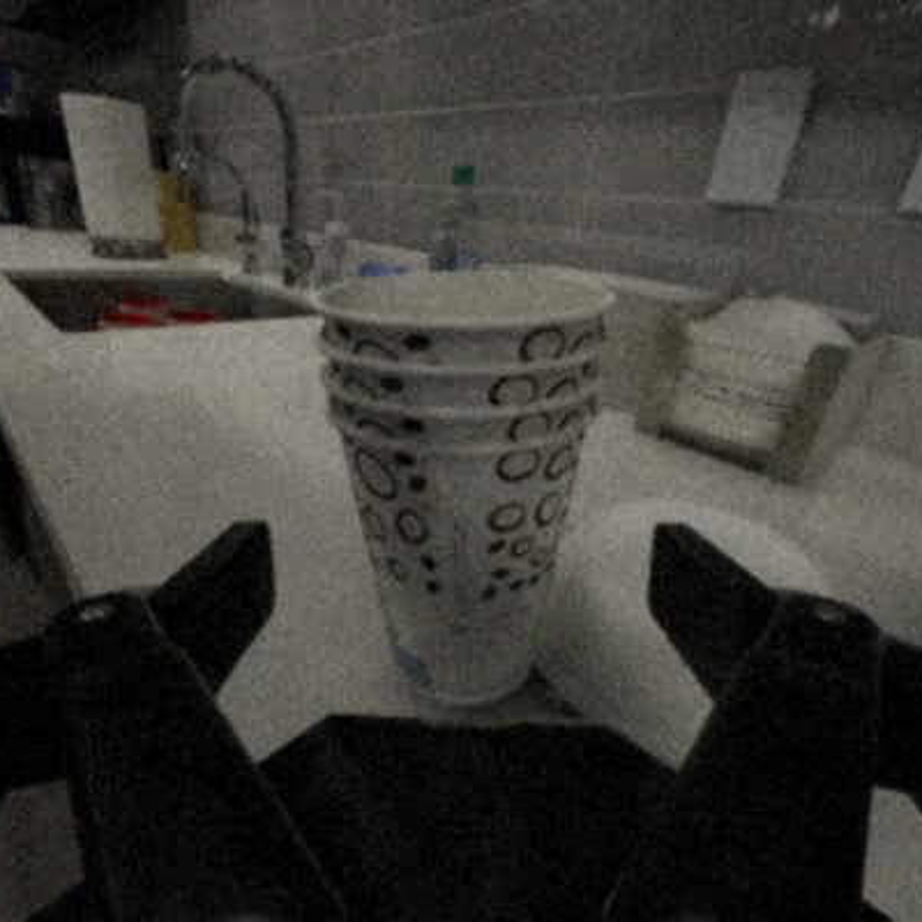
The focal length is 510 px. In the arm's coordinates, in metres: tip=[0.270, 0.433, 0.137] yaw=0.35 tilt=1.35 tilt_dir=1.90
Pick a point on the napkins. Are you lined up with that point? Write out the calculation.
Napkins: at (720, 386)
Spot straight below the gripper: (432, 776)
Error right in the picture ≈ 0.220 m
Error up in the picture ≈ 0.297 m
Picture right, in the arm's axes = (cos(yaw), sin(yaw)) = (cos(0.35), sin(0.35)) = (0.939, 0.343)
Picture up, in the arm's axes = (-sin(yaw), cos(yaw)) = (-0.343, 0.939)
Move = error right × picture right + error up × picture up = 0.220 × (0.939, 0.343) + 0.297 × (-0.343, 0.939) = (0.105, 0.354) m
Target = tip + move = (0.270, 0.433) + (0.105, 0.354) = (0.375, 0.787) m
Distance to move = √(0.105² + 0.354²) = 0.369 m
Lined up (within 0.02 m)? 0.369 ≥ 0.02, so no
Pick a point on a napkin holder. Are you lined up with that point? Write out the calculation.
Napkin holder: at (826, 393)
Spot straight below the gripper: (432, 776)
Error right in the picture ≈ 0.266 m
Error up in the picture ≈ 0.242 m
Picture right, in the arm's axes = (cos(yaw), sin(yaw)) = (cos(0.35), sin(0.35)) = (0.939, 0.343)
Picture up, in the arm's axes = (-sin(yaw), cos(yaw)) = (-0.343, 0.939)
Move = error right × picture right + error up × picture up = 0.266 × (0.939, 0.343) + 0.242 × (-0.343, 0.939) = (0.167, 0.318) m
Target = tip + move = (0.270, 0.433) + (0.167, 0.318) = (0.437, 0.751) m
Distance to move = √(0.167² + 0.318²) = 0.359 m
Lined up (within 0.02 m)? 0.359 ≥ 0.02, so no
